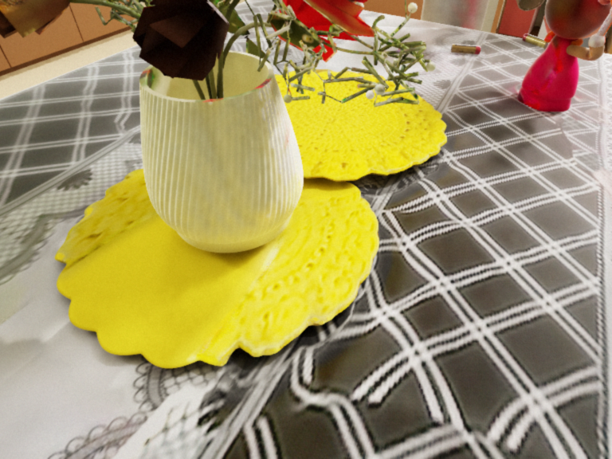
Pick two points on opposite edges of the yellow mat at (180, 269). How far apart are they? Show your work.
Physical size ≈ 23.9 cm
Edge pixels: (66, 264), (365, 278)
Size in the image = √((365 − 66)² + (278 − 264)²) = 299 px
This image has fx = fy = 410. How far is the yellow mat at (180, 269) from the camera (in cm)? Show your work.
Distance = focal length × physical size / size in the image = 410 × 23.9 / 299 = 32.8 cm
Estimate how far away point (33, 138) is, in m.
0.472
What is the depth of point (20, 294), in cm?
31.4
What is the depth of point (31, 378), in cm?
26.6
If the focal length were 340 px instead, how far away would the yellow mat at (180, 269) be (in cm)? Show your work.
Distance = focal length × physical size / size in the image = 340 × 23.9 / 299 = 27.2 cm
